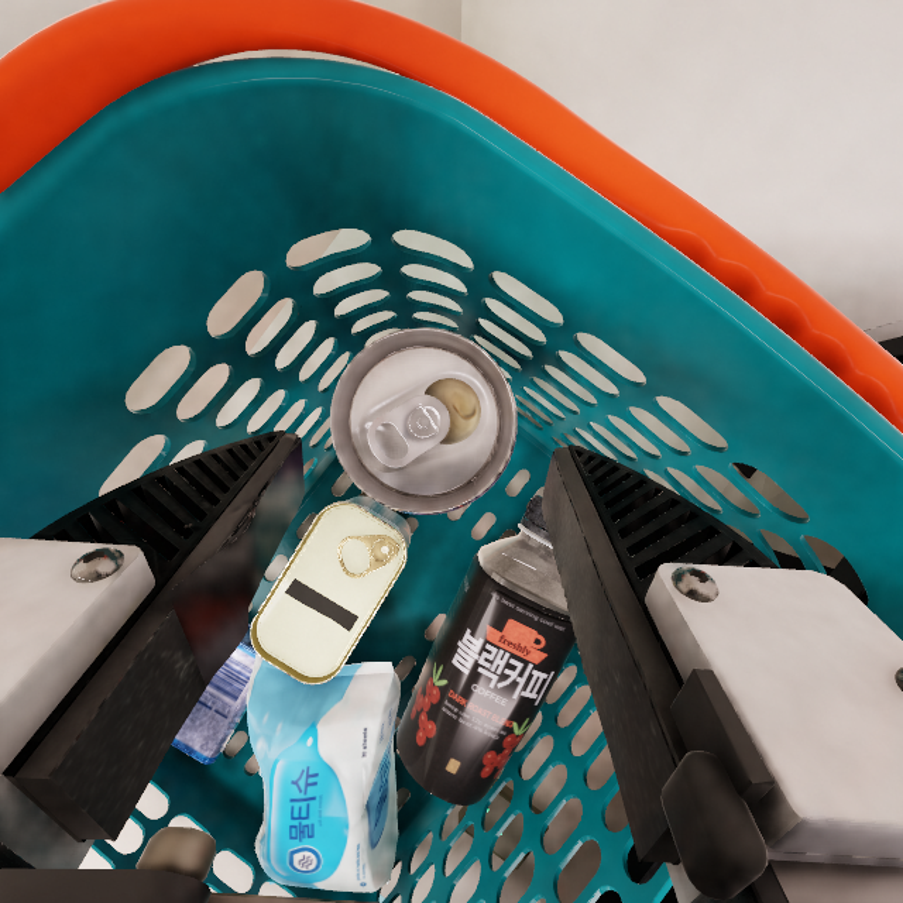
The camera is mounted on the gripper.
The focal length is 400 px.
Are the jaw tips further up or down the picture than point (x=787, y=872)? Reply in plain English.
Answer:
In the picture, the jaw tips appear further up.
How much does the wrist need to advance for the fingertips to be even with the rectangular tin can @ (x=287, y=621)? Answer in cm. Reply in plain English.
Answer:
In the gripper's forward direction, the gap from the tips to the rectangular tin can @ (x=287, y=621) measures 3.3 cm.
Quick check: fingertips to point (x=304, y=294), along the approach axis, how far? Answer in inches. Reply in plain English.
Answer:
The along-axis distance from the fingertips to point (x=304, y=294) works out to 1.5 in.
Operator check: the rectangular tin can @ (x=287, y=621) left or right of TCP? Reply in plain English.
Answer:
To bring the tool in line with the rectangular tin can @ (x=287, y=621), nudge it left.
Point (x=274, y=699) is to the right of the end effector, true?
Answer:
No.
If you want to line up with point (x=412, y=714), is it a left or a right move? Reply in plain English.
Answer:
The side of the gripper that point (x=412, y=714) is on is the left.
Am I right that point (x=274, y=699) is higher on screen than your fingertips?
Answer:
No.
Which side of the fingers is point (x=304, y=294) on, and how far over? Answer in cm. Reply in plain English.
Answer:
The sideways correction needed to align the end effector with point (x=304, y=294) is 4.5 cm left.
